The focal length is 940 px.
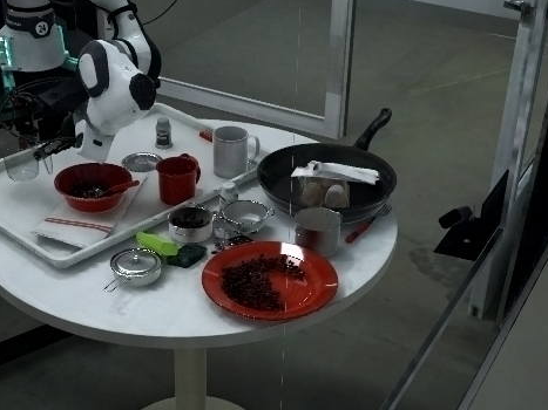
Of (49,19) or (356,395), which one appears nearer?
(49,19)

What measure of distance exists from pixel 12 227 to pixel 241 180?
51.3cm

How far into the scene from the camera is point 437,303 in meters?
3.017

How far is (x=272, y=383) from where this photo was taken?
2659 mm

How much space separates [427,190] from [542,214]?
700mm

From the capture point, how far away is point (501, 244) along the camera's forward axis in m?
2.903

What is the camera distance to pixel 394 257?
3.248 meters

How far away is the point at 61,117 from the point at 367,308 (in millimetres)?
1148

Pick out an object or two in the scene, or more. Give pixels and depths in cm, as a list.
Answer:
- metal bowl [239, 218]: 200.3 cm
- red bowl [87, 172]: 208.0 cm
- small grey shaker [162, 144]: 227.9 cm
- mug [231, 158]: 213.5 cm
- red plate [317, 296]: 175.6 cm

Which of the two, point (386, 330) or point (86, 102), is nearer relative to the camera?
point (86, 102)

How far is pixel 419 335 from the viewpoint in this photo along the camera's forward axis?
9.421ft

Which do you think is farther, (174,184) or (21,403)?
(21,403)

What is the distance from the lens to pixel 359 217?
78.80 inches

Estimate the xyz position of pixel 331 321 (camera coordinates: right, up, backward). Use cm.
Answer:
(17.8, -36.0, -291.8)

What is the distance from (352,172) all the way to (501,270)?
121.1cm

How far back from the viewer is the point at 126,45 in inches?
73.90

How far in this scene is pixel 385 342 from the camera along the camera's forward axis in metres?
2.836

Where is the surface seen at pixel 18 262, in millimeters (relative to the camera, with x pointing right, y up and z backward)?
(-499, -113, -1848)
